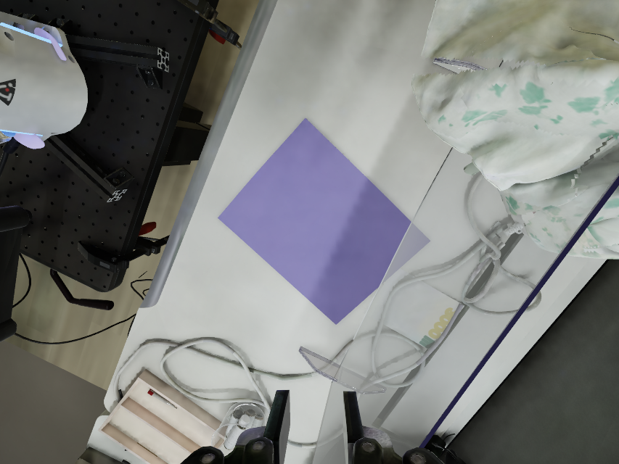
Range to the surface at (x=175, y=169)? Use centimeters. Digits only. -> 137.7
what is distance of the surface at (x=46, y=176) to the camera
Use centimeters. Digits only. -> 62.1
what depth is the light grey cable at pixel (x=115, y=392) at
Use centimeters. Digits only. -> 76.6
Range to the purple sheet at pixel (x=339, y=249)? Use centimeters. Digits only. -> 60.0
20 cm: is the surface at (x=155, y=90) farther than that from the camera? -> Yes.
